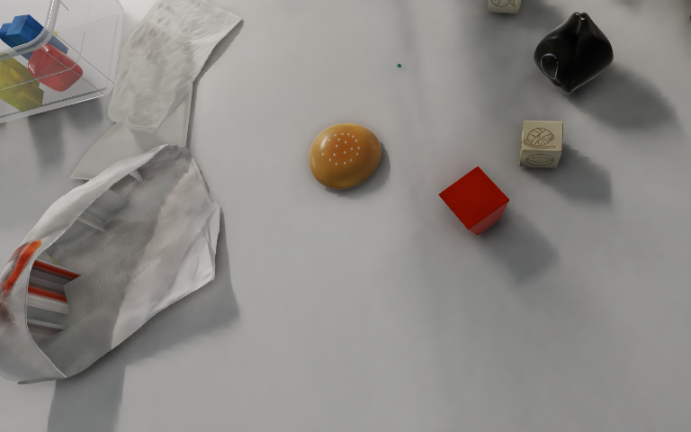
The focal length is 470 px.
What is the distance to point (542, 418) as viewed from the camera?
1.117 feet

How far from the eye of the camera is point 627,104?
0.411 meters

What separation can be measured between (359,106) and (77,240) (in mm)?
333

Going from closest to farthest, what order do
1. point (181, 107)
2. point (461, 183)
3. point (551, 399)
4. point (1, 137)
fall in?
point (551, 399)
point (461, 183)
point (181, 107)
point (1, 137)

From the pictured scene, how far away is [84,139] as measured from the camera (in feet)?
1.881

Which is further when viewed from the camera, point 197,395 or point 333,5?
point 333,5

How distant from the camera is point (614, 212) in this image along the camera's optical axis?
1.248ft

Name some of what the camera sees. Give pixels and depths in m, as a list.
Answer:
- red block [484, 202]: 0.378 m
- wooden block [537, 139]: 0.388 m
- golden-brown dome toy [329, 166]: 0.446 m

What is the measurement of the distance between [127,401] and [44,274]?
14.9cm

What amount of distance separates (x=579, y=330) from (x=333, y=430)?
0.676 ft

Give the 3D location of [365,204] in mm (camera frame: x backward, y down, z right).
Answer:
(-441, -11, 19)

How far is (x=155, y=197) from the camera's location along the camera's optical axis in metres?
0.502

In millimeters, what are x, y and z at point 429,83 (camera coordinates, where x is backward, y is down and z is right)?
(-473, -134, 85)

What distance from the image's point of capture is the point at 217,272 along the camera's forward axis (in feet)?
1.496

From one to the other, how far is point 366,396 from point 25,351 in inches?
11.77

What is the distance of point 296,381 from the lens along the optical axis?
0.397m

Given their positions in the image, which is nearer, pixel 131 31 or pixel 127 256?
pixel 127 256

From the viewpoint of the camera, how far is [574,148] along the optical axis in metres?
0.409
